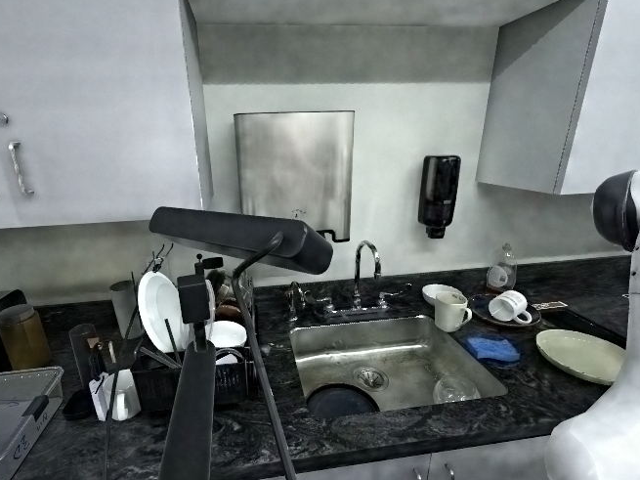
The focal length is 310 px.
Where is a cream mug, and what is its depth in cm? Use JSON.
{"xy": [451, 321], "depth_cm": 102.1}
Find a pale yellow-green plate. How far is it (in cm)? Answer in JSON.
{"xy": [586, 359], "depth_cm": 88.7}
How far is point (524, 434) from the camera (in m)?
0.710
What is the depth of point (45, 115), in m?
0.648
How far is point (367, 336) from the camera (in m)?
1.158
